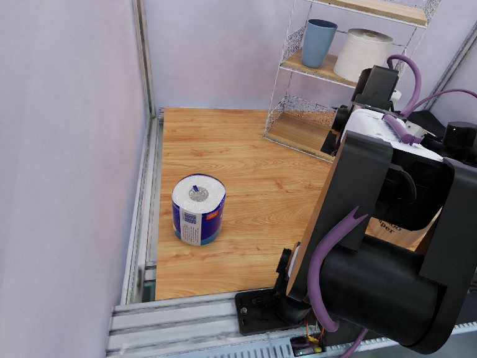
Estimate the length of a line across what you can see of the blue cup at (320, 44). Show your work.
Physical size ≈ 7.0 cm
Edge pixels: (303, 41), (330, 46)
Apparent size = √((330 − 303)² + (46 − 41)²) = 27 px
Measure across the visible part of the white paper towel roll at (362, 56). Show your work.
Physical size ≈ 14.2 cm
Edge pixels: (353, 81), (372, 30)
Apparent size = √((372 − 353)² + (81 − 30)²) = 54 px
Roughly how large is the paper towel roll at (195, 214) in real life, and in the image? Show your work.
Physical size ≈ 15.3 cm
Edge pixels: (191, 244), (201, 174)
Apparent size = √((201 − 191)² + (244 − 174)²) = 71 px
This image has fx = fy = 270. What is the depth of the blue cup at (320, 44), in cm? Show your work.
Distance from the camera = focal length × physical size ÷ apparent size = 270 × 7.0 ÷ 27 = 70.0 cm
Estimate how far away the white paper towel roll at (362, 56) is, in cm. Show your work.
Distance from the camera = focal length × physical size ÷ apparent size = 270 × 14.2 ÷ 54 = 71.0 cm
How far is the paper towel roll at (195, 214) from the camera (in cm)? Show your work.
Distance from the camera = focal length × physical size ÷ apparent size = 270 × 15.3 ÷ 71 = 58.2 cm
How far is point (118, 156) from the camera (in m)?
0.559
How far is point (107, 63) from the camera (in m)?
0.498
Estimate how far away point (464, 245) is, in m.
0.155
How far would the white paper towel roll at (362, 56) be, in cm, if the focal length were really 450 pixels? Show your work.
Distance from the camera = focal length × physical size ÷ apparent size = 450 × 14.2 ÷ 54 = 118.3 cm
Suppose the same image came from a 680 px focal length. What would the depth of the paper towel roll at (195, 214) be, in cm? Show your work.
Distance from the camera = focal length × physical size ÷ apparent size = 680 × 15.3 ÷ 71 = 146.5 cm
